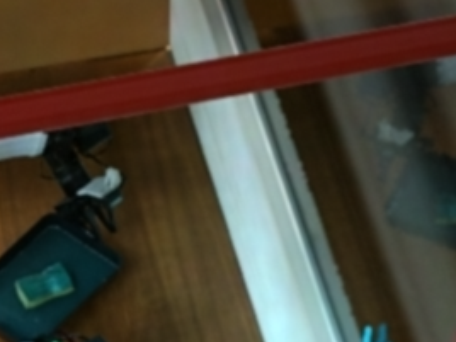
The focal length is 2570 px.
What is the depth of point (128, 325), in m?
4.667
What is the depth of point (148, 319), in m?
4.679
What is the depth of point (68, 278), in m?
4.684
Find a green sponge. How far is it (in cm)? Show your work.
Pixel: (51, 276)
Endpoints: (18, 295), (69, 275)
Apparent span = √((69 − 18)² + (295 − 275)²) = 55 px
Real span ≈ 9.9 cm
Distance = focal length × real span / apparent span = 2570 × 9.9 / 55 = 462.6 cm
